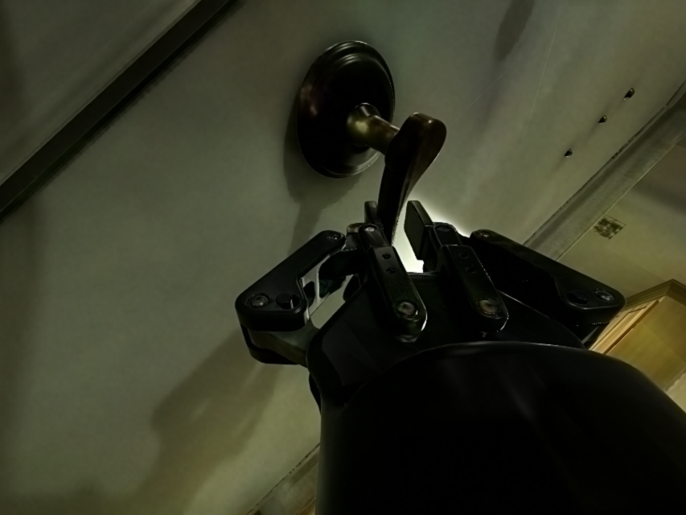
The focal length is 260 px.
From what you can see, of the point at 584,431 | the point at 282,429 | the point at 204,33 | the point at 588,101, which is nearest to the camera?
the point at 584,431

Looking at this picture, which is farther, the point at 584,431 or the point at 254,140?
the point at 254,140

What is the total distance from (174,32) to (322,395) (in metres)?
0.123

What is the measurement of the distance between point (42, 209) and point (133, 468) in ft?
0.913

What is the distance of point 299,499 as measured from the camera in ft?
3.075

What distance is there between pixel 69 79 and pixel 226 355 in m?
0.201

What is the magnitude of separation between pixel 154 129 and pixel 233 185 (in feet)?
0.125

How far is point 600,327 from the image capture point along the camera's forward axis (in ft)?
0.284

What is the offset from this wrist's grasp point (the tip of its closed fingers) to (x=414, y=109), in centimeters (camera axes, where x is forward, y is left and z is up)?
(0.5, -1.7, 7.3)

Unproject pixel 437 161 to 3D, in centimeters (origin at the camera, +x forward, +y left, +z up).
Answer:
(23.2, -8.7, 8.7)

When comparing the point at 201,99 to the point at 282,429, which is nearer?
the point at 201,99

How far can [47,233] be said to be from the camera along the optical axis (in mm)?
105

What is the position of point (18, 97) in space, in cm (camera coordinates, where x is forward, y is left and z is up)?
(7.3, 8.5, 4.2)

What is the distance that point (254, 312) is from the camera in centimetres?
8.3

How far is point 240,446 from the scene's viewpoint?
1.316 ft

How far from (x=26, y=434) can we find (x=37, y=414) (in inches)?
0.67

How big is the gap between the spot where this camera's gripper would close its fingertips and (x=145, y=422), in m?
0.255

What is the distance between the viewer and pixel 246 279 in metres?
0.183

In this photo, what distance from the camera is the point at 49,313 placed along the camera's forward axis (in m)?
0.123

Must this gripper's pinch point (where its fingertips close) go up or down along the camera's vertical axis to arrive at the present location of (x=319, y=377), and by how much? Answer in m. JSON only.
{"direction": "down", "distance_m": 0.059}

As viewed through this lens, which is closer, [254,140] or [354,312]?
[354,312]

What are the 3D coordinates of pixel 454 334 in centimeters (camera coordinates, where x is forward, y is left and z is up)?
(7.6, -3.4, -2.3)

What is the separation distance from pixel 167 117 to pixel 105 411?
0.200 m

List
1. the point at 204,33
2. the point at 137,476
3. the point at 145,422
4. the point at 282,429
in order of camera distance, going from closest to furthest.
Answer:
the point at 204,33, the point at 145,422, the point at 137,476, the point at 282,429

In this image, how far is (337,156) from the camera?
0.465ft

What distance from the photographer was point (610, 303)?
8.2cm

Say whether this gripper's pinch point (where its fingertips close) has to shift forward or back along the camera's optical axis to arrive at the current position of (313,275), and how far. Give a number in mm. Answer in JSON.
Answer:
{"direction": "back", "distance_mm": 63}
